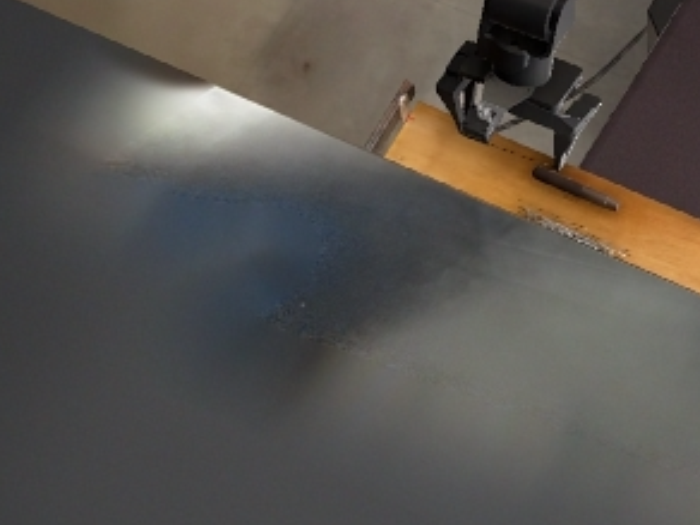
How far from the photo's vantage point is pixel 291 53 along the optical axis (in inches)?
146.24

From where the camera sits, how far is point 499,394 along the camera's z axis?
8.181 feet

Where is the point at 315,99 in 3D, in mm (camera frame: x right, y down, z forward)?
(-44, -208, 3673)

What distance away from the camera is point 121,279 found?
2.592 meters

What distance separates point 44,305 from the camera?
258.4 centimetres

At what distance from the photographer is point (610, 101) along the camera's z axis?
363.0cm

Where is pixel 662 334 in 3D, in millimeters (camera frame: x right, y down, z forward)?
(274, 63, 2510)

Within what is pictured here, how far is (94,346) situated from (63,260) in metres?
0.098

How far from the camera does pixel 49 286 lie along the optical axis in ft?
8.512

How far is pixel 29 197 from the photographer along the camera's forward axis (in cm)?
264.7

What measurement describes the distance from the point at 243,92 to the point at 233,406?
122.7cm

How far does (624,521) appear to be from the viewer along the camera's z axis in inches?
95.20

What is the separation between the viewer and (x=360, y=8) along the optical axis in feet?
12.282

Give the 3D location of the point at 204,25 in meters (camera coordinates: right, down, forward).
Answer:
(-0.189, -0.310, 3.751)

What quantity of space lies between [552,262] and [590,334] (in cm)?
8.2
